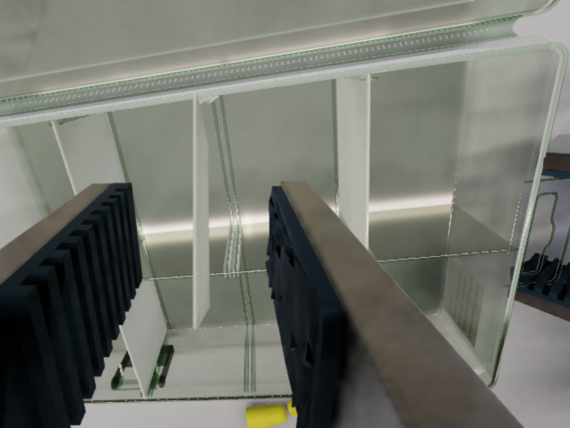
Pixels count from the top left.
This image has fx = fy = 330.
[request] Looking at this photo, what's the depth of the yellow foam earplug at 274,414 (cm)? Format: JSON
[reply] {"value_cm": 20.9}
[request] Would you say the divider at 199,311 lies more than 10cm from where the camera is? Format: JSON
[reply] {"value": false}
[request] How far apart, point to point, are the yellow foam earplug at 274,414 and the divider at 199,311 (cm)? Format: JSON
[reply] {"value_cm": 15.6}
